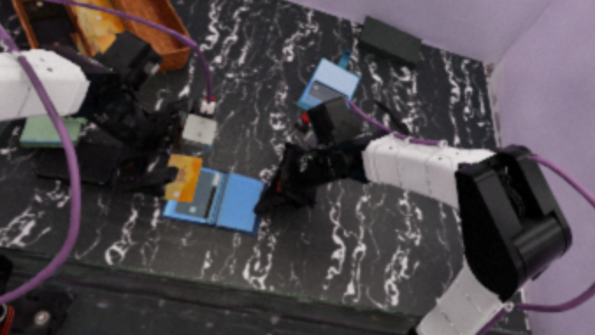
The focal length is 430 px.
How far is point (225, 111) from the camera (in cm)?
85.7
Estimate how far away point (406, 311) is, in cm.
75.2
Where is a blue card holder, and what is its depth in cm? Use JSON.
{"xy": [230, 216], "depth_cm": 72.8}
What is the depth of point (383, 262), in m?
0.79
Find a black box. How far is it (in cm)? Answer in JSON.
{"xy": [402, 42], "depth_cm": 111.0}
